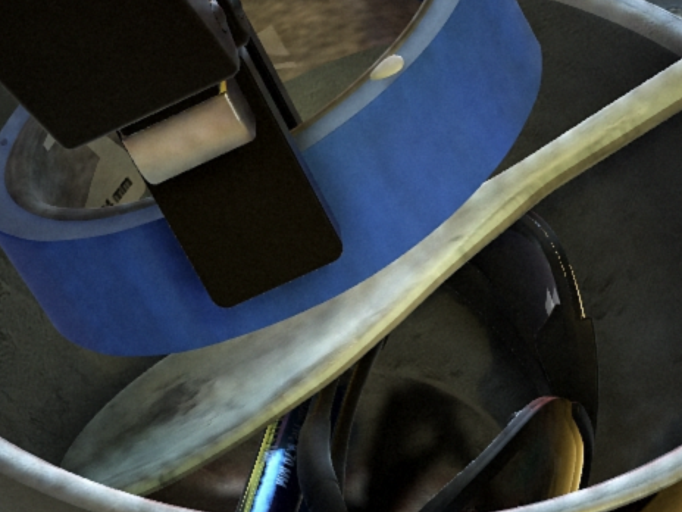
1. I'm trying to tell which is farther from the camera, the spot at (x=670, y=137) or the spot at (x=243, y=306).
the spot at (x=670, y=137)
2. Guess how far the spot at (x=590, y=61) is from the lens.
59.1 centimetres
3. How far is it from the spot at (x=138, y=375) over to the spot at (x=590, y=61)?
12.0 centimetres
4. Guess how far the spot at (x=138, y=375) is from the lens.
59.0 centimetres
5. What's the length of the vector from the spot at (x=676, y=356) to the spot at (x=243, y=306)?
17.5 centimetres
6. Would you say the spot at (x=676, y=356) sits under 100 centimetres away from the camera? Yes or no?
yes
